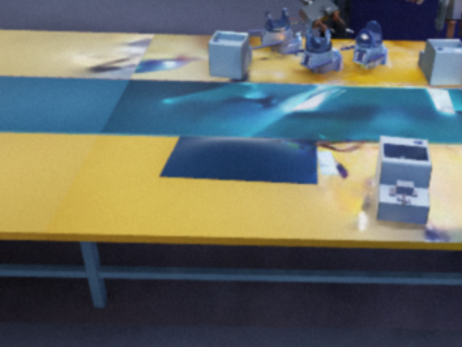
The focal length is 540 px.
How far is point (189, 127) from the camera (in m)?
1.741
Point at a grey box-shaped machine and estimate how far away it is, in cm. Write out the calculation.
Position in the image: (449, 58)
Edge pixels: (443, 39), (443, 84)
Apparent size = 84 - 39 = 45 px
True size ≈ 18.0 cm
Depth = focal length × true size / apparent size = 540 × 18.0 / 45 = 216.0 cm
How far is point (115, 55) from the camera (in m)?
2.179
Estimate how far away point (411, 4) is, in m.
3.043
